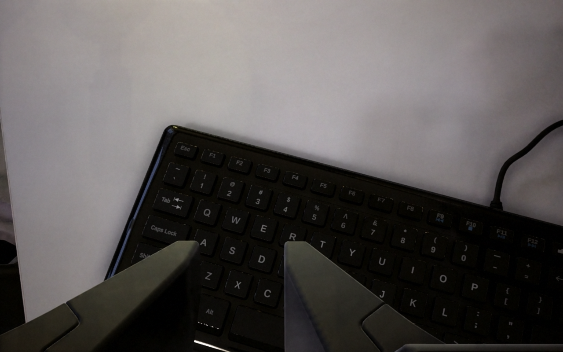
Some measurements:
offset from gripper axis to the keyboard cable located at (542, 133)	Right by 186 mm and down by 49 mm
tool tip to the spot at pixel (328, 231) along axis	239 mm
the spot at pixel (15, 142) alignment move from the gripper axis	Left by 185 mm and down by 61 mm
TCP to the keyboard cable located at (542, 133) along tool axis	289 mm
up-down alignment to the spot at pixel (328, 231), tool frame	Down by 100 mm
